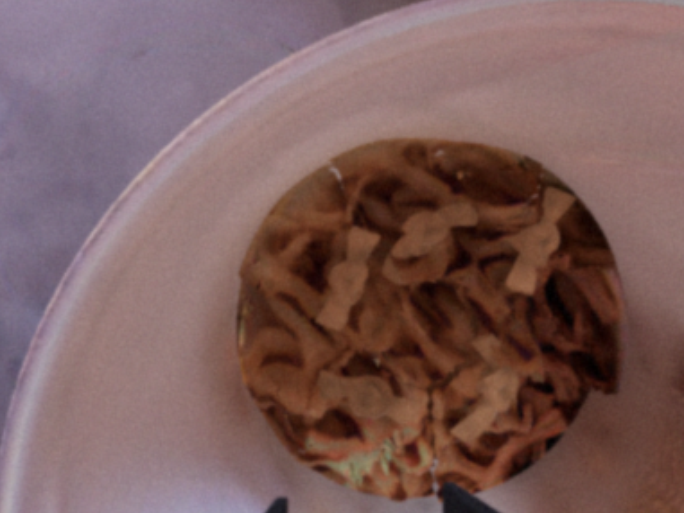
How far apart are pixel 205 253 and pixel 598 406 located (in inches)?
11.15

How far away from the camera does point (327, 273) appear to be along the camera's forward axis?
26.1 cm

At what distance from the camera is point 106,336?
112mm

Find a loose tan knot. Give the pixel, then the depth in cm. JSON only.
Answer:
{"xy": [535, 235], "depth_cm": 23.3}

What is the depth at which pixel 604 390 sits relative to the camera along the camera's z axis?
0.271 metres

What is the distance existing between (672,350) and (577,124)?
6.07 inches

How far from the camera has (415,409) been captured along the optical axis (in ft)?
0.853

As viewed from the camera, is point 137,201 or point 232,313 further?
point 232,313

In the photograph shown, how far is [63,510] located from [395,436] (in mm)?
195

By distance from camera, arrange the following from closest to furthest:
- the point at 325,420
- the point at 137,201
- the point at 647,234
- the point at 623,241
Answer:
the point at 137,201 < the point at 647,234 < the point at 623,241 < the point at 325,420

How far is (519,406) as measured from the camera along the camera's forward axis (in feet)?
0.935

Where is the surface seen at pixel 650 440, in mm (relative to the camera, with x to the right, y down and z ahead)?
(178, 102, 247)

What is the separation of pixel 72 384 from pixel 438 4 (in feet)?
0.453

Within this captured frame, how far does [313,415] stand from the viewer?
259mm

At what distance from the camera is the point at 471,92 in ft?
0.478

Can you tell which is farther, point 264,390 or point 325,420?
point 325,420

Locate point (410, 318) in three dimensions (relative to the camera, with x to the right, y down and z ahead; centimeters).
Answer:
(4.4, 3.7, 26.4)

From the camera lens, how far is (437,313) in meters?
0.281
